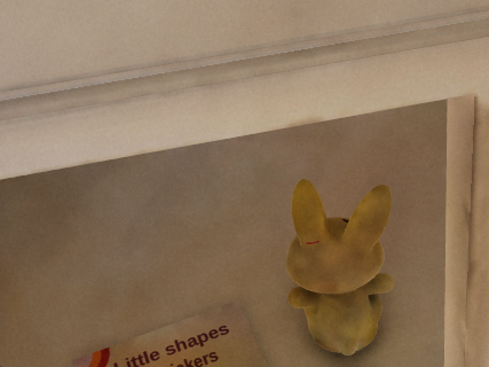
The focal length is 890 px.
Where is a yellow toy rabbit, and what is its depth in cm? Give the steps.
Position in the image: (345, 287)
Edge pixels: (285, 264), (378, 271)
Apparent span = √((378 − 285)² + (271 − 264)²) = 93 px
True span ≈ 5.2 cm
Distance from the camera = focal length × true span ÷ apparent span = 890 × 5.2 ÷ 93 = 49.8 cm
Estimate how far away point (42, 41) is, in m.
0.182
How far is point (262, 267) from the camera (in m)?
0.582
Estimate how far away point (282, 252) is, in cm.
59.0
